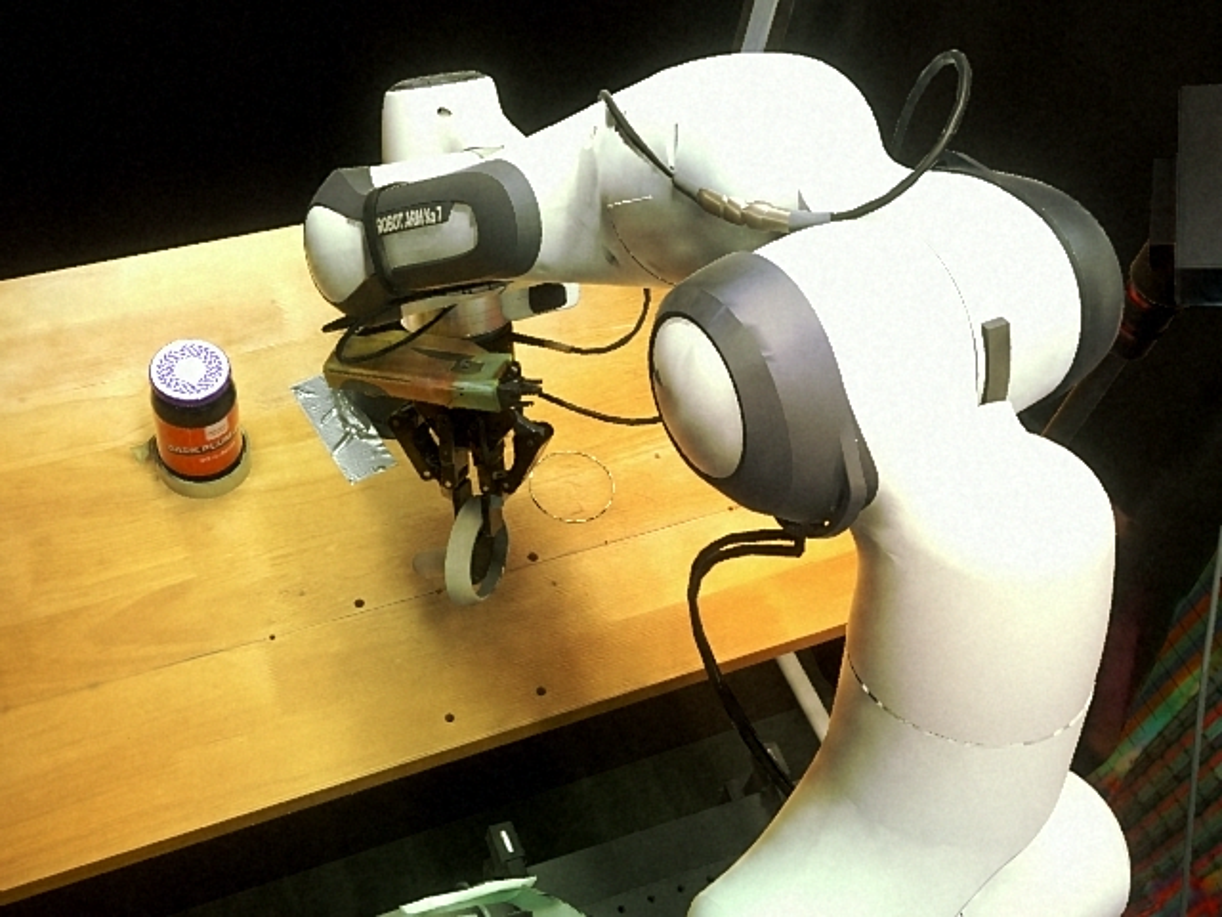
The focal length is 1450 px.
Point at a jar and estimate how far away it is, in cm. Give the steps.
Location: (216, 434)
Edge pixels: (156, 438), (240, 426)
Span in the image = √((240 − 156)² + (438 − 426)²) = 85 px
True span ≈ 7.0 cm
Depth = focal length × true span / span in the image = 1450 × 7.0 / 85 = 119.4 cm
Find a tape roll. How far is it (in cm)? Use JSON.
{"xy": [188, 488], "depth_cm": 126.8}
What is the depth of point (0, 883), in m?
1.07
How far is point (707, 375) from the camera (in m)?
0.57
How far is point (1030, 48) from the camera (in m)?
1.34
